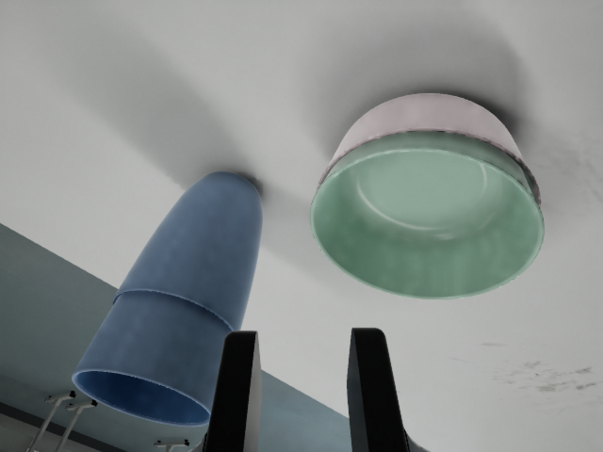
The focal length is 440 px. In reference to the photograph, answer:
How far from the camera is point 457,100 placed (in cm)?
22.2

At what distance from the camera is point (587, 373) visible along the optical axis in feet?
1.400

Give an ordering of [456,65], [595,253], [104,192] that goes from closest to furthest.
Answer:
[456,65]
[595,253]
[104,192]

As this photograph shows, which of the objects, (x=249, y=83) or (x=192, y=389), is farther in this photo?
(x=249, y=83)

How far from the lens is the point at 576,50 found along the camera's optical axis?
0.676 feet

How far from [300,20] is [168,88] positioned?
0.095 meters

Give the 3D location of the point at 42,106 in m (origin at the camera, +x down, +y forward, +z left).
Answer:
(-0.081, 0.302, 0.176)

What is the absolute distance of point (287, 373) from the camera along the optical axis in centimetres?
58.0

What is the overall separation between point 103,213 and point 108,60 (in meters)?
0.161

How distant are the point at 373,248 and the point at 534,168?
10.5 cm

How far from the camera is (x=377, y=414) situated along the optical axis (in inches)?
2.83

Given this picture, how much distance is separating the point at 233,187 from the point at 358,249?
0.092 meters

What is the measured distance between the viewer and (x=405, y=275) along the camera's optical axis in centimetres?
27.9

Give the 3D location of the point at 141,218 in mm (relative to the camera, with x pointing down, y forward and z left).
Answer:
(-6, 380, 137)

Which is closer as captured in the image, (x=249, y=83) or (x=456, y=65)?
(x=456, y=65)

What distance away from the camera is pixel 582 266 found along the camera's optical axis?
315 millimetres

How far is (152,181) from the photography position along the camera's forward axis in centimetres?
33.9

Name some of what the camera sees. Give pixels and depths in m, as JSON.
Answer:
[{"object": "green bowl", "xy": [403, 192], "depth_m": 0.267}, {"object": "blue cup", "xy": [221, 253], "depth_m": 0.260}, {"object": "pink bowl", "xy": [377, 121], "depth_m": 0.220}]
